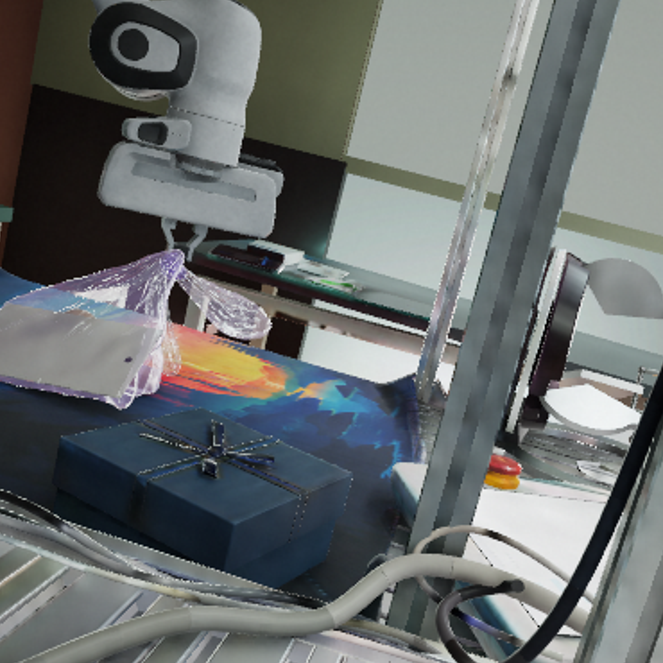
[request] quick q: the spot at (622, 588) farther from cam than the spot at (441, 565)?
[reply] no
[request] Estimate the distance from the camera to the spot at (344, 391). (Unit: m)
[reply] 1.153
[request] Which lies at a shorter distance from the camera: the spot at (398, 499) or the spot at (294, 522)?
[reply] spot at (294, 522)
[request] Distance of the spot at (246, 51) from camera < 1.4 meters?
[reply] yes
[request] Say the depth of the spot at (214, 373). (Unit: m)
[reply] 1.089
